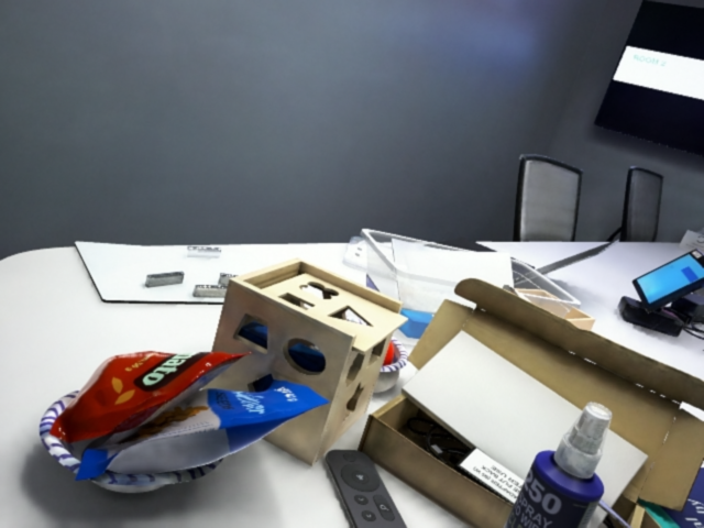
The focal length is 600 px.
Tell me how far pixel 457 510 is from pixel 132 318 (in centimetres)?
45.1

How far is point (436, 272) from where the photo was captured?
102.8cm

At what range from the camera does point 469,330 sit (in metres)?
0.736

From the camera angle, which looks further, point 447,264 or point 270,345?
point 447,264

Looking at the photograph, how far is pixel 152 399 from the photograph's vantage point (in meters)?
0.455

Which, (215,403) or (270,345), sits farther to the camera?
(270,345)

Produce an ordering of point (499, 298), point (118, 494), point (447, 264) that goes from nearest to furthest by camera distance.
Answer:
point (118, 494)
point (499, 298)
point (447, 264)

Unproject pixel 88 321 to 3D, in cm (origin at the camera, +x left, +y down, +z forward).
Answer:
(31.5, 6.9, 71.3)

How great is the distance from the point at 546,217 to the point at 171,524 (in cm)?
203.6

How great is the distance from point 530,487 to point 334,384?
194 millimetres

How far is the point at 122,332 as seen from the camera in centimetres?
71.2

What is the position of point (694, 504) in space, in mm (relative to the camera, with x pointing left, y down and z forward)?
(-360, 253, 627)

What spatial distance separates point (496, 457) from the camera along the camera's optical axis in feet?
2.002

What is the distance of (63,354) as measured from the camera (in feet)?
2.081

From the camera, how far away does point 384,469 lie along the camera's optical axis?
23.81 inches

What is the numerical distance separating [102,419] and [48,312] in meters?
0.304

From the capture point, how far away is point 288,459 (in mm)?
579
